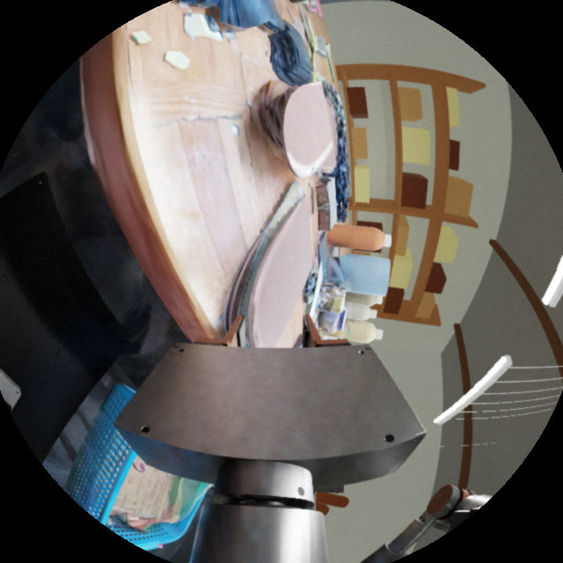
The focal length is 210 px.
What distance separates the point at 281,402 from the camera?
0.291 ft

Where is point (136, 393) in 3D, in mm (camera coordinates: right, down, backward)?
(-78, 60, -81)

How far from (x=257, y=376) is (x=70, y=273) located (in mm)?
463

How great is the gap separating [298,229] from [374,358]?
26.4 centimetres

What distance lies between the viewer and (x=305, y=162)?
9.91 inches

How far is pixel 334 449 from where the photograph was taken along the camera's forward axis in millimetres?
61

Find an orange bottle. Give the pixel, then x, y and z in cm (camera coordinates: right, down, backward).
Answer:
(359, 237), at (24.0, -13.7, -60.0)

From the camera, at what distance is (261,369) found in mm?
114

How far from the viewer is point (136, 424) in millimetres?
63

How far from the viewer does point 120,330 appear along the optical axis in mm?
405

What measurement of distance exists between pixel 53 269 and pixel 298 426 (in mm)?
498

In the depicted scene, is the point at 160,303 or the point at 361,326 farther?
the point at 361,326

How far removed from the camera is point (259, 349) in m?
0.134

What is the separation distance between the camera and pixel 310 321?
194 millimetres

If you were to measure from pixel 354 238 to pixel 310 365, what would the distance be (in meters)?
0.563

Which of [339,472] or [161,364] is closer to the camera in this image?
[339,472]

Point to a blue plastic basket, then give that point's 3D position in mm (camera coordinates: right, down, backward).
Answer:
(127, 396), at (-297, 222, -281)

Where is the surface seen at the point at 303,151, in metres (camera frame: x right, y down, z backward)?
(0.030, -0.175, -0.241)

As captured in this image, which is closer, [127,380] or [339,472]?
[339,472]
